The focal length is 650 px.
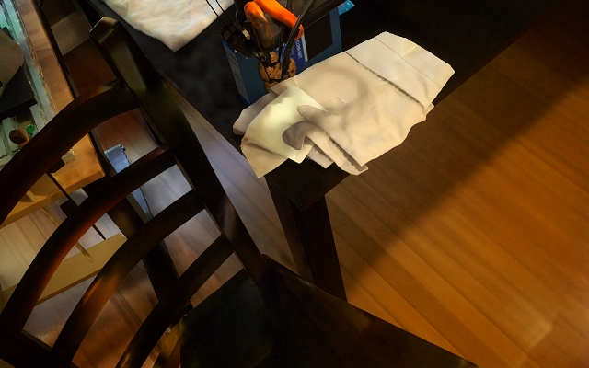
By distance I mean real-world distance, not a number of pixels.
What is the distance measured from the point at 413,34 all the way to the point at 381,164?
793 millimetres

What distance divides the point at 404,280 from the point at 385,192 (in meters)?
0.273

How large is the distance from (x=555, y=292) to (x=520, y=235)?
0.571 ft

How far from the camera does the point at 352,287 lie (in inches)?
67.63

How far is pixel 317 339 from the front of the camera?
46.86 inches

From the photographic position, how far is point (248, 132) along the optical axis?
1031mm

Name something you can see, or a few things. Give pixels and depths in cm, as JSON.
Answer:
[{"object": "white cloth", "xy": [352, 95], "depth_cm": 105.9}, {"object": "napkin", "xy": [259, 154], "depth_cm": 103.9}, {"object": "black chair", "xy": [304, 321], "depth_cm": 121.2}]

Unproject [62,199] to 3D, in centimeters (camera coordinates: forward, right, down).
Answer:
(201.4, -71.9, 4.7)

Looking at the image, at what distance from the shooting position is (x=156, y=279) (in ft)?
5.640

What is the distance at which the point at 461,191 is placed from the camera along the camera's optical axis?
1.819m

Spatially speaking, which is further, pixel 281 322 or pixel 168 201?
pixel 168 201

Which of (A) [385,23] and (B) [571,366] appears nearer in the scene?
(A) [385,23]

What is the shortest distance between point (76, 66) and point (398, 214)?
1278mm

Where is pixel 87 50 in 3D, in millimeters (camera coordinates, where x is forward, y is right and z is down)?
(2351, -746, -483)

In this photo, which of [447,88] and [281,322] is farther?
[281,322]

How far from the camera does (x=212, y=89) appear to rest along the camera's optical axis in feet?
3.756

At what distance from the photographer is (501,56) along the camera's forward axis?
80.78 inches

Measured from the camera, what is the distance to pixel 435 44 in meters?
1.122
